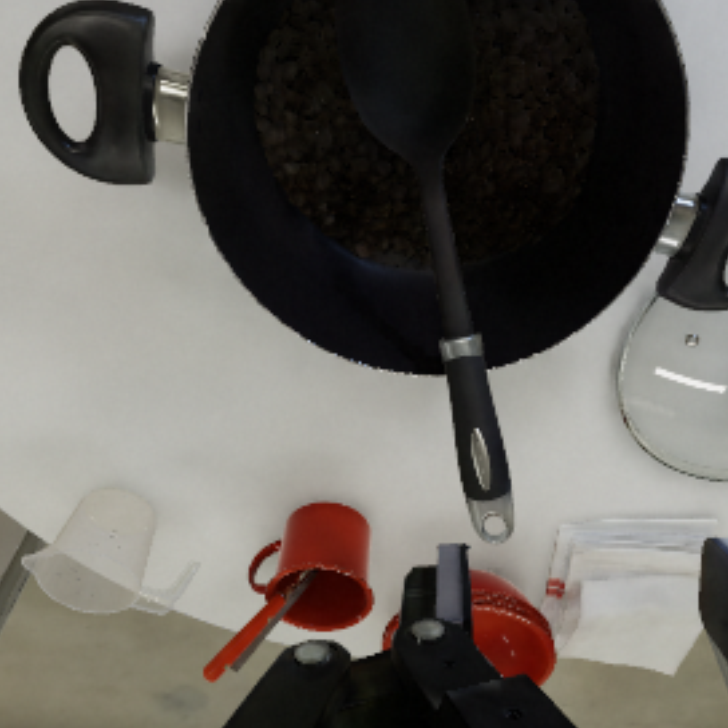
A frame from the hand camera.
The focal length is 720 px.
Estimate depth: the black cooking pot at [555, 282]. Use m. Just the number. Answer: 0.451
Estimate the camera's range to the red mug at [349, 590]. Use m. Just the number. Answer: 0.643
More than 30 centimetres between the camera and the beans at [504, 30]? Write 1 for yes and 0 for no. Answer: 1
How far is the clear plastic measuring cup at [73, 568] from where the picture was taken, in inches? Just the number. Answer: 25.2
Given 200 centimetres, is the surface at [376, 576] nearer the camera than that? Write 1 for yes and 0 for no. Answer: 1
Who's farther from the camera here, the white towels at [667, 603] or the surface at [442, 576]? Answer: white towels at [667, 603]
